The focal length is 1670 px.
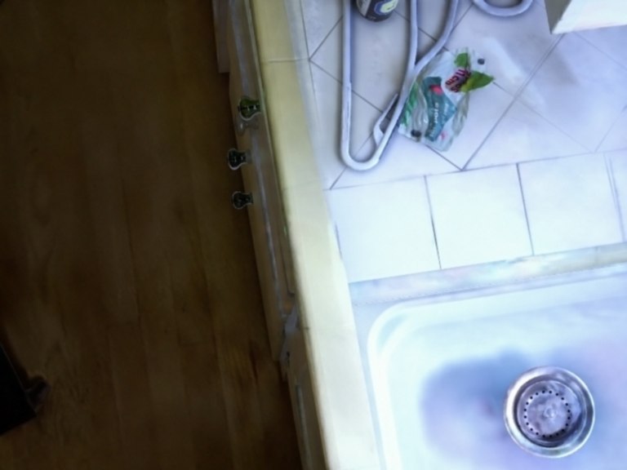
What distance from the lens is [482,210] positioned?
6.179ft

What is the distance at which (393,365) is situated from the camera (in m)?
2.00

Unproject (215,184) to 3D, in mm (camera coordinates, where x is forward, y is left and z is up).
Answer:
(2787, 164, 84)

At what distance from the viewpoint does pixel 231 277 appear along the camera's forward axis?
9.045ft

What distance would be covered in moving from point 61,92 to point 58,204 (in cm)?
19.3

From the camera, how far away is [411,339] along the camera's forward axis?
6.593 feet

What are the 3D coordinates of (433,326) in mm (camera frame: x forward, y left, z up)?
(2000, -144, -110)

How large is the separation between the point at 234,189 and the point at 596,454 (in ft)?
3.17

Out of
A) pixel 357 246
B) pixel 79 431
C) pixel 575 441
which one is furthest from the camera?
pixel 79 431

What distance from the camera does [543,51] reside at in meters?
1.92

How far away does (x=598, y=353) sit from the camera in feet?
6.71

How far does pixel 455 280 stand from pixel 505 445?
260mm

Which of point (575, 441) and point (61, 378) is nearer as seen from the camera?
point (575, 441)

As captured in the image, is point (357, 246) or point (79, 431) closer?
point (357, 246)

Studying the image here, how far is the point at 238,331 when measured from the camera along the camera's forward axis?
2.74m

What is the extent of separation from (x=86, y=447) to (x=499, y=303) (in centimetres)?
98.0

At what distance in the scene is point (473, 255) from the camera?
1873 mm
